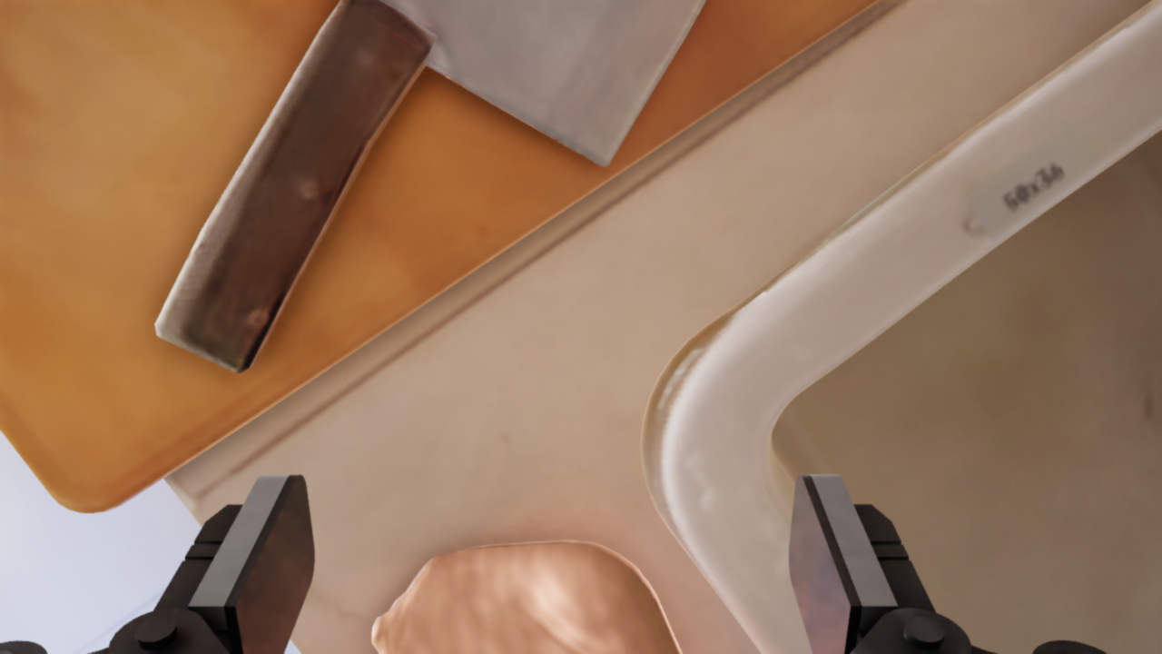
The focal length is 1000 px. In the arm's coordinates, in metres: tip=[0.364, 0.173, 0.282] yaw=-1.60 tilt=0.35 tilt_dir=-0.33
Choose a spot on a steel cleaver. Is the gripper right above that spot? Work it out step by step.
Steel cleaver: at (516, 68)
Where the gripper would land: (511, 369)
Offset right in the image ~ 0.001 m
Offset up in the image ~ 0.105 m
Image right, in the arm's axes = (cos(yaw), sin(yaw)) = (cos(-1.60), sin(-1.60)) = (-0.029, -1.000)
Image up, in the arm's axes = (-sin(yaw), cos(yaw)) = (1.000, -0.029)
Move = offset right * image right + offset up * image up = 0.001 * (-0.029, -1.000) + 0.105 * (1.000, -0.029) = (0.105, -0.004) m
New position = tip + move = (0.364, 0.173) + (0.105, -0.004) = (0.469, 0.169) m
Distance to move = sqrt(0.105**2 + (-0.004)**2) = 0.105 m
Lined up (within 0.02 m)? 0.105 >= 0.02, so no
